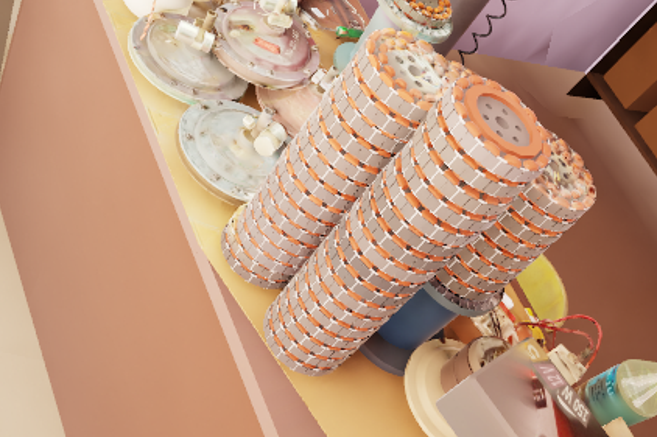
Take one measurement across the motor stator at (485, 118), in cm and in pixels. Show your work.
Real span: about 11.7 cm
Opposite edges: (451, 84), (540, 173)
Apparent span = sqrt((540 - 451)^2 + (173 - 84)^2) = 126 px
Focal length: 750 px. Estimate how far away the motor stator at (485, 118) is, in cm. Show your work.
Depth = focal length * real span / apparent span = 750 * 11.7 / 126 = 69.6 cm
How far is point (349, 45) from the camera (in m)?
1.425
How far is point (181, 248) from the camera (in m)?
1.056
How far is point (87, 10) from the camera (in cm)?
123.2
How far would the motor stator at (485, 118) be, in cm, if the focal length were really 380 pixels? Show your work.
Depth = focal length * real span / apparent span = 380 * 11.7 / 126 = 35.3 cm
